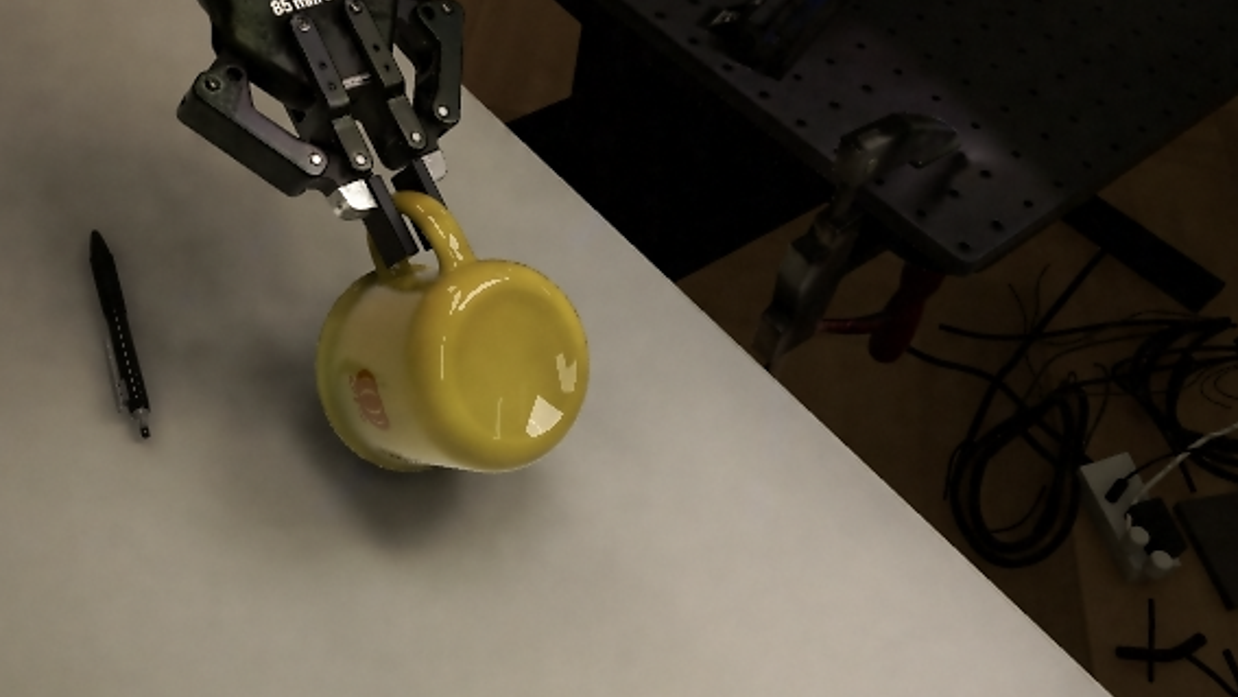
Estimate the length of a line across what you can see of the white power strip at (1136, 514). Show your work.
Physical size ≈ 8.5 cm
Endpoints: (1099, 535), (1163, 500)
Apparent size = sqrt((1163 - 1099)^2 + (535 - 500)^2) = 73 px
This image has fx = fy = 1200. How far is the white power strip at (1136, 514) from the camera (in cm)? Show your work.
Depth = focal length * physical size / apparent size = 1200 * 8.5 / 73 = 139.7 cm
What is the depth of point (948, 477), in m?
1.52
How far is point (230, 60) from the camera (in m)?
0.47
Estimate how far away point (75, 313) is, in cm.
59.8
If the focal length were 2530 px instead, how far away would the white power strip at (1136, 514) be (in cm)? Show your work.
Depth = focal length * physical size / apparent size = 2530 * 8.5 / 73 = 294.6 cm
